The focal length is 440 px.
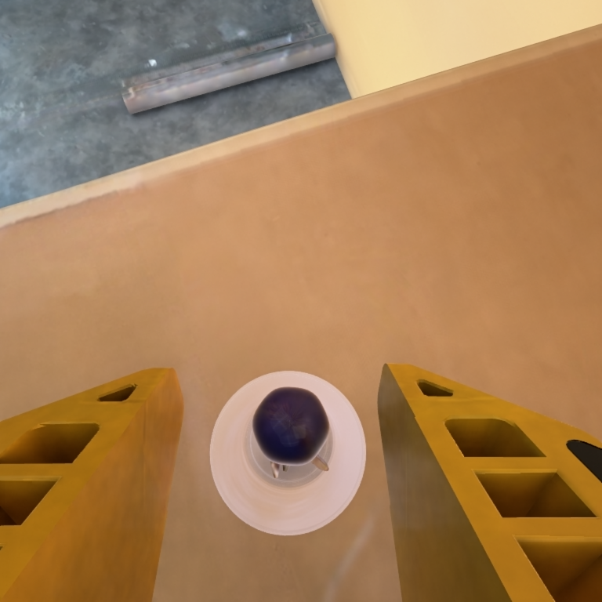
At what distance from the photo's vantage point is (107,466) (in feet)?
0.204

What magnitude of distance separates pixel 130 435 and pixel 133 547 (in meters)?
0.019

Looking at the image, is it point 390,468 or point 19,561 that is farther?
point 390,468

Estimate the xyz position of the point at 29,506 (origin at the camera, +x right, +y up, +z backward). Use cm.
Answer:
(-3.8, -2.9, -6.2)

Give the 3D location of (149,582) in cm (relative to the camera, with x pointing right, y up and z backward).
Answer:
(-2.7, -5.1, -7.9)

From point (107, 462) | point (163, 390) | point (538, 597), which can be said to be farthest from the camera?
point (163, 390)

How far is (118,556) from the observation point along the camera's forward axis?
0.066m

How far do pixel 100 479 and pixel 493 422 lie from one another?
5.9 centimetres

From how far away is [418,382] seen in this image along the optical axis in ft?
0.268

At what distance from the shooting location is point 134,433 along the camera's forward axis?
7.1 centimetres

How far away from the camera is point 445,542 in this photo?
57mm

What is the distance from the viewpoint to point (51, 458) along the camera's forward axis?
0.240 feet

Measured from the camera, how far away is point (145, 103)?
39.90 inches

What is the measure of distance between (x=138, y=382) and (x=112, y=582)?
0.031 meters

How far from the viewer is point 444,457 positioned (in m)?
0.060

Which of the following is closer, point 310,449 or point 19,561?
point 19,561
